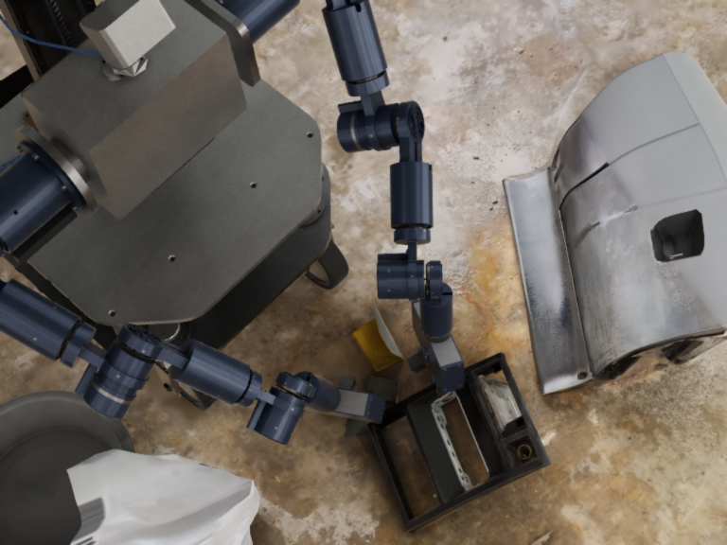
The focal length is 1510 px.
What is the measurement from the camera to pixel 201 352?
7.843 feet

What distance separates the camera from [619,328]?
2739 mm

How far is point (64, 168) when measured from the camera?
2299mm

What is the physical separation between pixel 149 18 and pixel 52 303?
0.493 metres

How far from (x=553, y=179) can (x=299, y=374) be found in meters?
0.767

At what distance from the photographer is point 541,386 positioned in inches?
111.75

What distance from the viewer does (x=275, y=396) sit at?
2.458 meters

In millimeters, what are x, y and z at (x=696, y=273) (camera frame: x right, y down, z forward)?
(599, 3, 2720)

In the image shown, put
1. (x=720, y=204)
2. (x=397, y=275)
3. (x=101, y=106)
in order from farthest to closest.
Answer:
(x=720, y=204)
(x=397, y=275)
(x=101, y=106)

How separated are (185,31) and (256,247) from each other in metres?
0.409

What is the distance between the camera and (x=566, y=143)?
9.759 ft

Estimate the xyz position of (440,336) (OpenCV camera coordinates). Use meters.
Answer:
(0.134, 0.111, 2.617)

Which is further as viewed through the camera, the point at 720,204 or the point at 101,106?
the point at 720,204

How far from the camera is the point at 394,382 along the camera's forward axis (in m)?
2.871

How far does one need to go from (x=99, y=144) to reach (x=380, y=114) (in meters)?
0.522

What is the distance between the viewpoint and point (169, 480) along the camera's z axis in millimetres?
2643

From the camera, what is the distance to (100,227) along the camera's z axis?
2631 millimetres

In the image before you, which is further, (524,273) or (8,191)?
(524,273)

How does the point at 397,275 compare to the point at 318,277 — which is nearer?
the point at 397,275

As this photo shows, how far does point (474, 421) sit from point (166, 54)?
88.4cm

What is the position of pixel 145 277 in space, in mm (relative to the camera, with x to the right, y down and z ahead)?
(-372, 9, 2574)

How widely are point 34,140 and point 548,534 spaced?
1141 mm

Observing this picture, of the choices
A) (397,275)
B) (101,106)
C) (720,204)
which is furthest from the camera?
(720,204)
